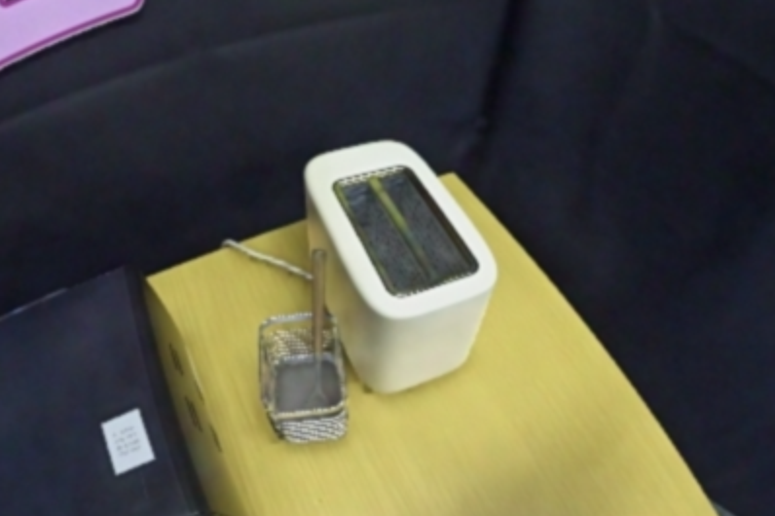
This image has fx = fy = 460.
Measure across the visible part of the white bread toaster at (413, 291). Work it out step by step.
Real span ~ 26.0 cm
Edge pixels: (355, 146), (446, 373)
Span in the image = sqrt((446 - 355)**2 + (373 - 146)**2) = 245 px
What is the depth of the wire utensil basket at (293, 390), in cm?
45.6
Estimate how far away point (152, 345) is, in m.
0.308
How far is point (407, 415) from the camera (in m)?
0.478
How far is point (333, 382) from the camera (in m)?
0.492
